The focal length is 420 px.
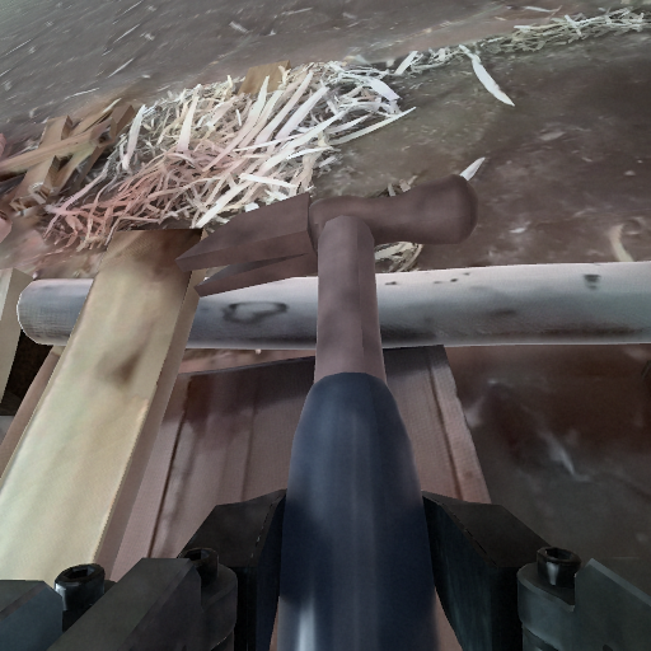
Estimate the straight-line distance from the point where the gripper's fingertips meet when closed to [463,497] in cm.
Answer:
8.1

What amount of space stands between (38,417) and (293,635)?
17.1cm

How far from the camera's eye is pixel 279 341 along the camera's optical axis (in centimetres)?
24.0

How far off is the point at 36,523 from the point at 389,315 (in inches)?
7.00

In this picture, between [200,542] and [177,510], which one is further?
[177,510]

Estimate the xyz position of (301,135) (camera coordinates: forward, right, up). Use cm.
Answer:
(46.3, -2.6, 20.8)

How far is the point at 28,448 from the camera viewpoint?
187mm

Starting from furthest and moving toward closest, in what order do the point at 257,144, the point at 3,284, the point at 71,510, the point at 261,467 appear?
the point at 257,144 → the point at 3,284 → the point at 261,467 → the point at 71,510

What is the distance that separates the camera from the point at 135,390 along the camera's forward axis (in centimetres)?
19.4

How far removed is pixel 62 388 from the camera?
0.202 metres

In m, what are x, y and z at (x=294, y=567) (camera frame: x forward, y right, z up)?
(0.087, -0.006, -0.050)

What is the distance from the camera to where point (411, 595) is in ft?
0.269

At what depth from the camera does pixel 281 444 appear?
0.728 ft

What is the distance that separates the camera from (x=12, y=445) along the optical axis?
24.8cm

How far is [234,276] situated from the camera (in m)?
0.165

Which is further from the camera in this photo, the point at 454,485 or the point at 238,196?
the point at 238,196

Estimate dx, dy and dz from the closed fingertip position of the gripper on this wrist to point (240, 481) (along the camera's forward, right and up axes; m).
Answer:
(0.097, -0.050, -0.030)

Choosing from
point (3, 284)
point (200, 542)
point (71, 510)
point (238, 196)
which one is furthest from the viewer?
point (238, 196)

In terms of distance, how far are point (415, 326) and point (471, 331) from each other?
2.9 centimetres

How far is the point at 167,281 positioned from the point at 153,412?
0.242ft

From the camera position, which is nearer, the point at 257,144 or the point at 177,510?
the point at 177,510

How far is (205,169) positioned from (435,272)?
1.085 ft

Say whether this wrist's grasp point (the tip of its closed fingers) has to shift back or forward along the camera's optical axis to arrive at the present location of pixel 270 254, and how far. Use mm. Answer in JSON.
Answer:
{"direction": "forward", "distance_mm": 39}

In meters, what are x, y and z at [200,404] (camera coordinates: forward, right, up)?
(0.259, -0.077, -0.049)

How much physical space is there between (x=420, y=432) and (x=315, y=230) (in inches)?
4.31

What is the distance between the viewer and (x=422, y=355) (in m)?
0.228

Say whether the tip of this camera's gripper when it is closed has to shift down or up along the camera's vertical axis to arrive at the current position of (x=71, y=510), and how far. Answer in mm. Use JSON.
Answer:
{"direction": "down", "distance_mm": 24}
